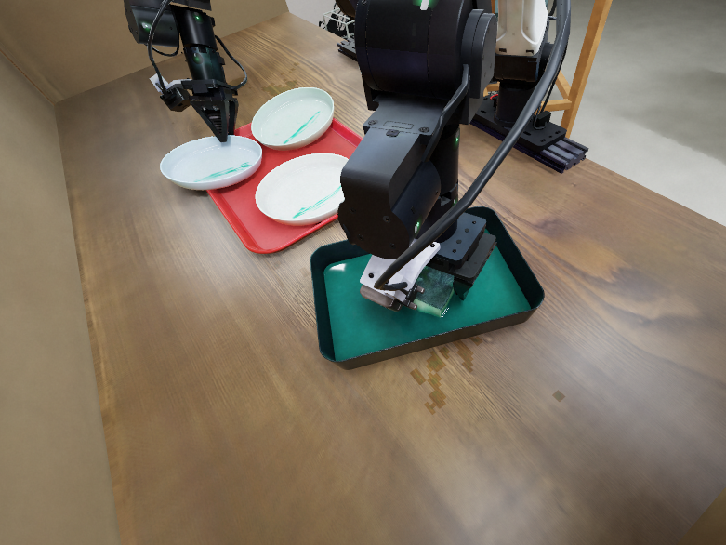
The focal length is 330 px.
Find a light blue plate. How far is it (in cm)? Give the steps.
Position in the image: (217, 169)
Opposite edges: (161, 162), (261, 162)
Apparent size = 261 − 161 = 100 px
Physical size ≈ 18.9 cm
Distance = focal length × physical size ÷ apparent size = 330 × 18.9 ÷ 100 = 62.4 cm
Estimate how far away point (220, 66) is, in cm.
63.0
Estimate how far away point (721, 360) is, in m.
0.358
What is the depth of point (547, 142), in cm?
55.3
